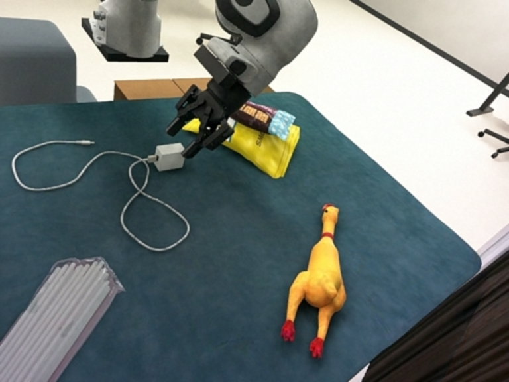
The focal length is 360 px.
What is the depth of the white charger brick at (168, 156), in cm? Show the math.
Physical span ≈ 4.8 cm
Opposite edges: (167, 144), (170, 169)
Span in pixels = √((170 - 167)² + (169 - 144)²) = 25 px
Depth = focal length × physical span / span in pixels = 360 × 4.8 / 25 = 69.1 cm
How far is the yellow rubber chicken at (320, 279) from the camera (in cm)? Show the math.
Physical span ≈ 7.4 cm
Opposite edges: (301, 272), (344, 289)
Span in pixels = √((344 - 301)² + (289 - 272)²) = 46 px
Depth = focal length × physical span / span in pixels = 360 × 7.4 / 46 = 57.9 cm
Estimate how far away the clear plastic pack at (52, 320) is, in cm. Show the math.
Physical span ≈ 8.0 cm
Opposite edges: (29, 302), (83, 344)
Span in pixels = √((83 - 29)² + (344 - 302)²) = 68 px
Depth = focal length × physical span / span in pixels = 360 × 8.0 / 68 = 42.4 cm
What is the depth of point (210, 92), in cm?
67.0
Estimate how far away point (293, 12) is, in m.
0.593
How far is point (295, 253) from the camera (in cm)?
64.6
